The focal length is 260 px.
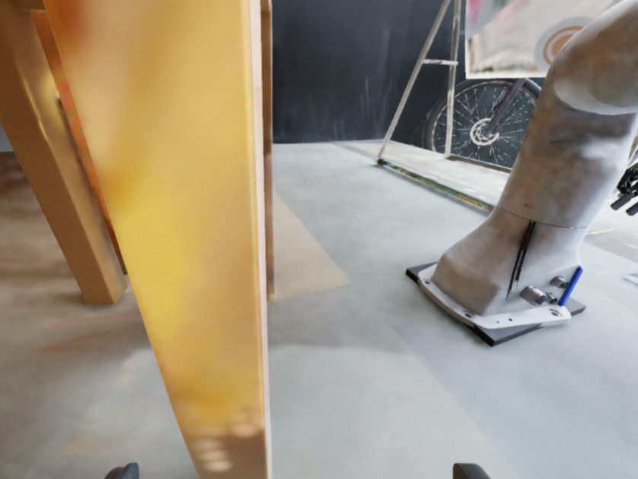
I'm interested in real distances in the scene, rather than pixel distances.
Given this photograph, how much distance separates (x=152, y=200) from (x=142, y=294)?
0.115 ft

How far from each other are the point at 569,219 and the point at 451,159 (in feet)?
3.681

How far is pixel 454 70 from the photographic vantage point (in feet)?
3.947

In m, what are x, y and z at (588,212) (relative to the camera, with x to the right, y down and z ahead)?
(0.339, -0.036, 0.387)

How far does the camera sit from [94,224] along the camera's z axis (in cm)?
33.1

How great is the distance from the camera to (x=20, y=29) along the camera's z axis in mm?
222

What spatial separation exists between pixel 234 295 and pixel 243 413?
0.071 meters

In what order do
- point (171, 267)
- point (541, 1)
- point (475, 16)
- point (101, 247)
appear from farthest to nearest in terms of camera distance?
1. point (475, 16)
2. point (541, 1)
3. point (101, 247)
4. point (171, 267)

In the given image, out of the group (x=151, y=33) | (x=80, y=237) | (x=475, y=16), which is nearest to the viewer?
(x=151, y=33)

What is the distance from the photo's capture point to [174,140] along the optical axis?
0.062 metres

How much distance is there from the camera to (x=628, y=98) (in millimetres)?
279

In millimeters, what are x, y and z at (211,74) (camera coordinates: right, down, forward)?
(-26, -38, 57)

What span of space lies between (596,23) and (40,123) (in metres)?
0.578

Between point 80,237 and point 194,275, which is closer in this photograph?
point 194,275

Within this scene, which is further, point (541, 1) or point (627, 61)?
point (541, 1)

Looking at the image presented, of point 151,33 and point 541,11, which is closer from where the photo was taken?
point 151,33

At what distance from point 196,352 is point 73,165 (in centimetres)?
35.3

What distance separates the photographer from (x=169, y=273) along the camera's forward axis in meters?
0.080

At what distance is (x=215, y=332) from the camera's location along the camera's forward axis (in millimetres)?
95

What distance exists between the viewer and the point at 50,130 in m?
0.258

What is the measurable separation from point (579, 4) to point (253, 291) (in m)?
1.226

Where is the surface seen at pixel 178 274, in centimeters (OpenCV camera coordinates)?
(-4.7, 1.1, 8.1)

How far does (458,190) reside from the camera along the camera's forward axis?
35.59 inches
